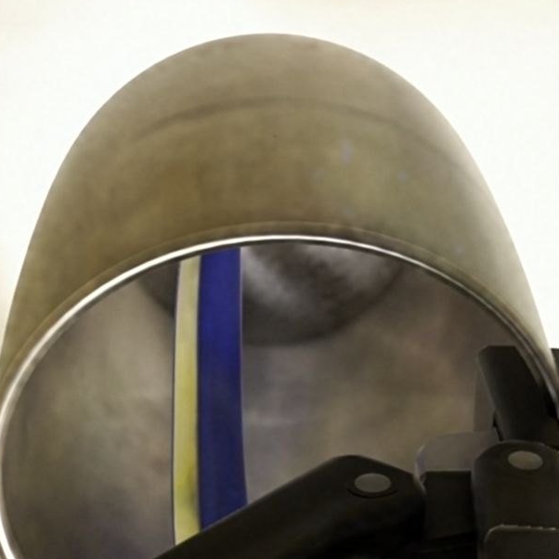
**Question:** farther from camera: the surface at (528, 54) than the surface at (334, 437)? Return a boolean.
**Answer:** true

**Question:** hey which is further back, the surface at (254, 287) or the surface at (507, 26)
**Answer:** surface at (507, 26)

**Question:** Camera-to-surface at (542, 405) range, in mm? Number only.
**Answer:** 142

